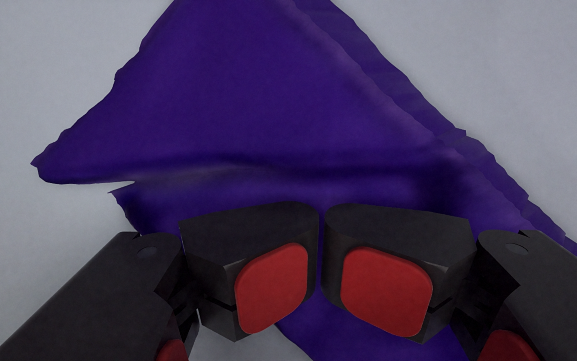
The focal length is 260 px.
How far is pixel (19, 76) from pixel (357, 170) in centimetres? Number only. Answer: 19.8
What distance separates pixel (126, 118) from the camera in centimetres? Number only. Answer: 13.9
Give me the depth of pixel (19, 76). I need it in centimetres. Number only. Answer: 14.7
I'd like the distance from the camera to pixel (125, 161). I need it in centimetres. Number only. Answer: 13.6
